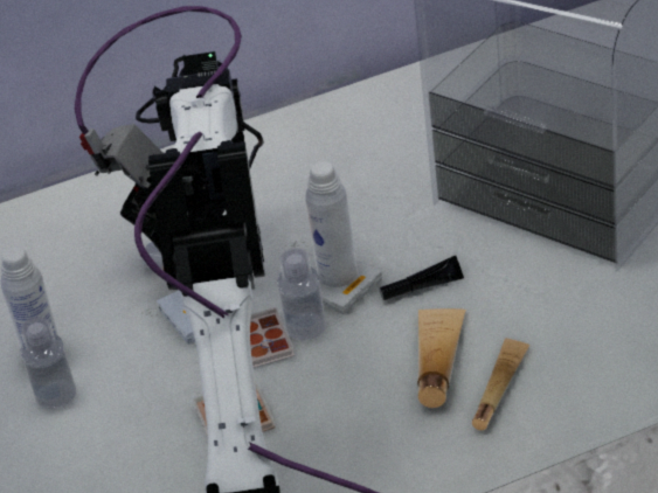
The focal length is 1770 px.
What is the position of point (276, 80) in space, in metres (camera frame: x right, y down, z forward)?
(-0.067, -0.213, 2.266)

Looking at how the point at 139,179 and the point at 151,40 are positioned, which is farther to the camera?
the point at 151,40

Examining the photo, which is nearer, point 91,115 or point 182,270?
point 182,270

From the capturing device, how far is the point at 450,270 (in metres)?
1.97

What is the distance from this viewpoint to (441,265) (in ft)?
6.47

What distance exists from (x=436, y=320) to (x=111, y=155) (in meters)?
0.40

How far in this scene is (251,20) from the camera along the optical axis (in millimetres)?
2199

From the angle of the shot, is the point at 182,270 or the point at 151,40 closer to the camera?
the point at 182,270

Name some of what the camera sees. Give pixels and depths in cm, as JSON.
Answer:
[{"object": "translucent grey bottle", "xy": [307, 314], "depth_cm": 190.4}, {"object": "thin tan cosmetic tube", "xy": [503, 368], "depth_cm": 184.2}, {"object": "short clear bottle", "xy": [44, 379], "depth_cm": 186.2}, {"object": "white bottle", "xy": [327, 222], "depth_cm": 190.7}, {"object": "beige cosmetic tube", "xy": [430, 344], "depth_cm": 186.9}]

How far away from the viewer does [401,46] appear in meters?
2.31

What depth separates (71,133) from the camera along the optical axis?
86.40 inches

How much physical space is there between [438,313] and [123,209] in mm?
363

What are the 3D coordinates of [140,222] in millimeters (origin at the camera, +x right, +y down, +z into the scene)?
(-166, -21, 1561)

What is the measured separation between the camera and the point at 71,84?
7.064 ft

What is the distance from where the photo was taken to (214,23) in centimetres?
218.1

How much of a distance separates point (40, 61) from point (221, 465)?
0.73 metres

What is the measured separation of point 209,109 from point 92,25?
0.43 metres

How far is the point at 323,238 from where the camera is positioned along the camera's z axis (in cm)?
192.4
